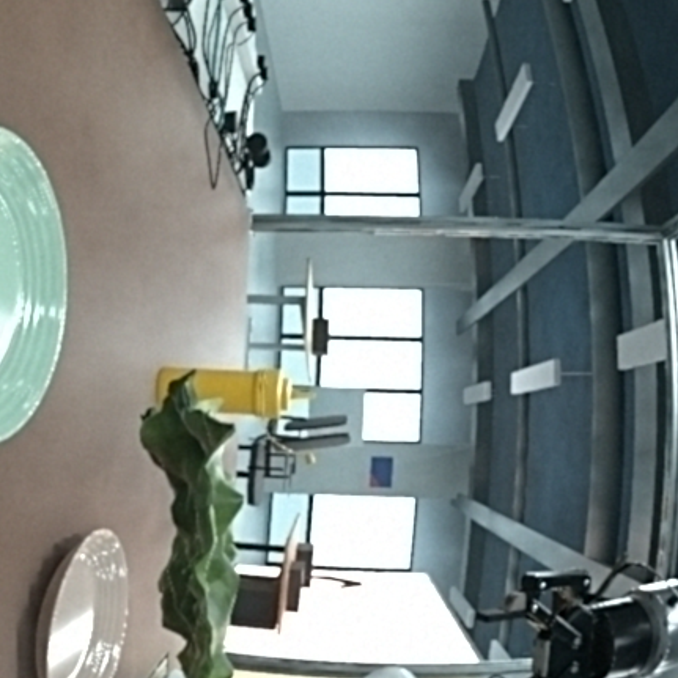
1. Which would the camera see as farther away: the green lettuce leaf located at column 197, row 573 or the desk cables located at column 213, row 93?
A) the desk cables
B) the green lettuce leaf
A
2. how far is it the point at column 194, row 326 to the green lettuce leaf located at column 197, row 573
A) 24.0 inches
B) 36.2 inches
B
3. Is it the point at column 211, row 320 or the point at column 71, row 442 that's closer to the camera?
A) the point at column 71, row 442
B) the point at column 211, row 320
A
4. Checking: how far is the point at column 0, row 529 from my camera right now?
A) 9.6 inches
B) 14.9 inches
B
